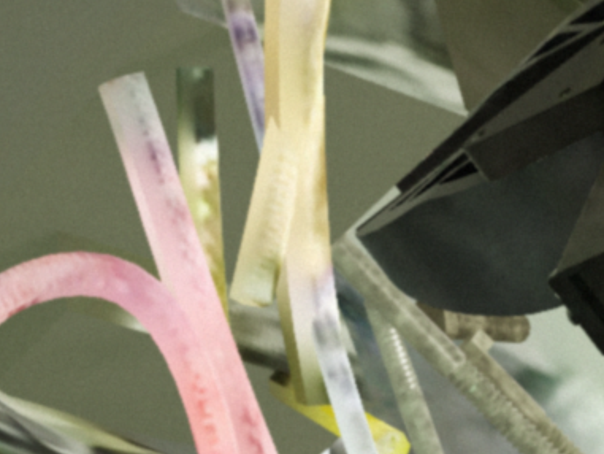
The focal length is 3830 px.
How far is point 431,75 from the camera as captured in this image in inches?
21.39

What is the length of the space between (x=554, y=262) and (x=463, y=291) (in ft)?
0.088

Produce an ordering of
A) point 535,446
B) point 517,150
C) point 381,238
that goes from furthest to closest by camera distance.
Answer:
point 535,446, point 381,238, point 517,150

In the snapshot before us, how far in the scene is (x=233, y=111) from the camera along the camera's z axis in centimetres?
53.5

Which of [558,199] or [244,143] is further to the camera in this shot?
[558,199]

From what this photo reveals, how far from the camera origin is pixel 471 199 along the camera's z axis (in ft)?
1.995

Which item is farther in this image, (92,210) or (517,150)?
(517,150)

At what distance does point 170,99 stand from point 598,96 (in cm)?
7.8

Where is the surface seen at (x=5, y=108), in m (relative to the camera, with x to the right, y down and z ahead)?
(-0.043, -0.017, 0.550)

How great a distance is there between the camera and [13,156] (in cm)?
54.3

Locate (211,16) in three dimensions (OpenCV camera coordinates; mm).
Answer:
(-12, -29, 521)

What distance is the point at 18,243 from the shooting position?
1.809ft

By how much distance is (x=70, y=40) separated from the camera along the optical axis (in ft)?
1.775

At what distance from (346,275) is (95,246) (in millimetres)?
131

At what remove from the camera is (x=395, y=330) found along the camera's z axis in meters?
0.681

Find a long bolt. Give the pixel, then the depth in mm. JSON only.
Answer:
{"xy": [343, 259], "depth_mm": 677}

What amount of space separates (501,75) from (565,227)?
11.4 centimetres

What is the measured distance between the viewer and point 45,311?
546mm
